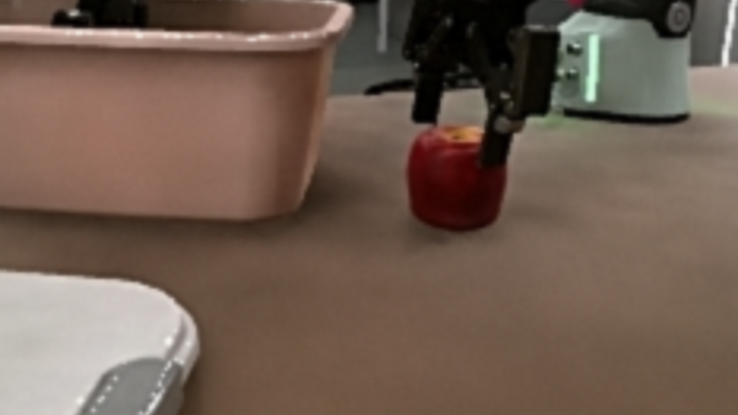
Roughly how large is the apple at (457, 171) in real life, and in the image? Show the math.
Actual span: about 8.1 cm
Endpoints: (457, 126), (457, 231)
Span in the image = 231 - 126 = 105 px
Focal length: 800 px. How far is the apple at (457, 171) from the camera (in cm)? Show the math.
Distance from the camera = focal length * actual span / span in the image = 800 * 8.1 / 105 = 61.7 cm
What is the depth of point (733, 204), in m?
0.66
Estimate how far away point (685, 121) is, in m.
0.91
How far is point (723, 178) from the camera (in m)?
0.72
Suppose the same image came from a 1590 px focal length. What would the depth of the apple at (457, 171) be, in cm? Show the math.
Distance from the camera = focal length * actual span / span in the image = 1590 * 8.1 / 105 = 122.7 cm
